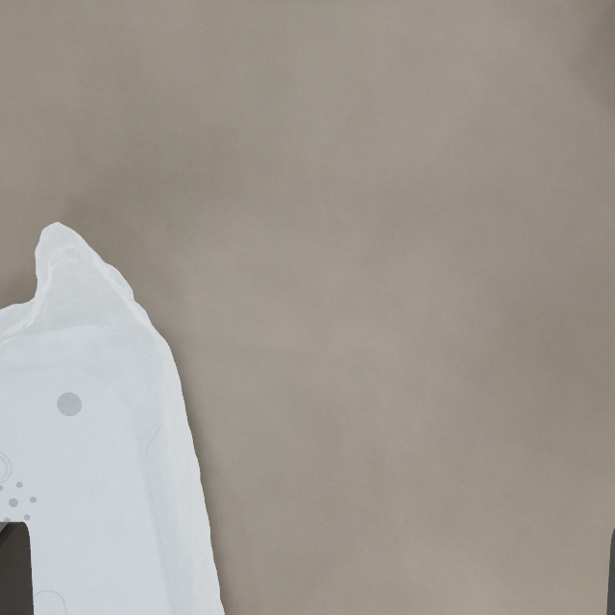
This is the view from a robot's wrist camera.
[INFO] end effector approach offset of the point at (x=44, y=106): 14.4 cm.
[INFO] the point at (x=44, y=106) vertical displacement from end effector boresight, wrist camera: Up 7.4 cm.
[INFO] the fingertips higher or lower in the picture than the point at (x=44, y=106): Lower.
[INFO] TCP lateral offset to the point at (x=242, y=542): Left 2.5 cm.
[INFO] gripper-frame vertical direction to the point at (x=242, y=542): Down.
